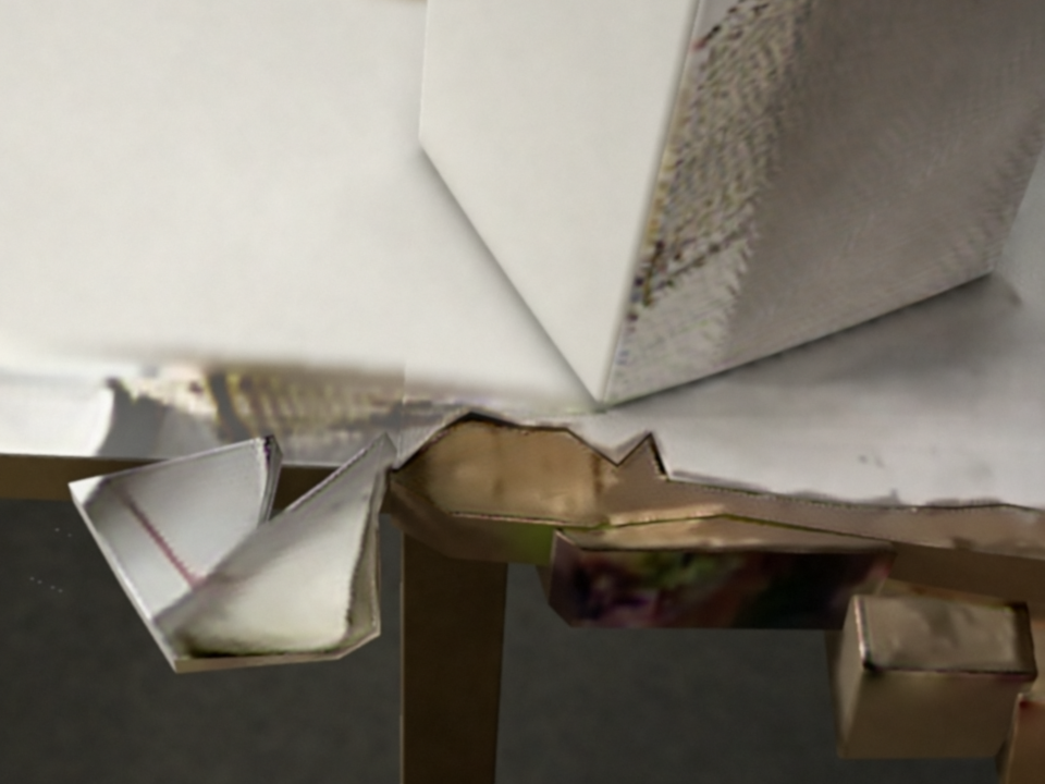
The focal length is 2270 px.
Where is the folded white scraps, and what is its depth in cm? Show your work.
Position in the image: (184, 570)
Endpoints: (110, 564), (378, 540)
Span in pixels = √((378 − 110)² + (564 − 540)²) = 269 px
Physical span ≈ 6.6 cm
Depth = focal length × physical span ÷ span in pixels = 2270 × 6.6 ÷ 269 = 55.7 cm
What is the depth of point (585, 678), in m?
1.439
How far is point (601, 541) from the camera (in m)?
0.563
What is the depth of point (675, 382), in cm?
58.4
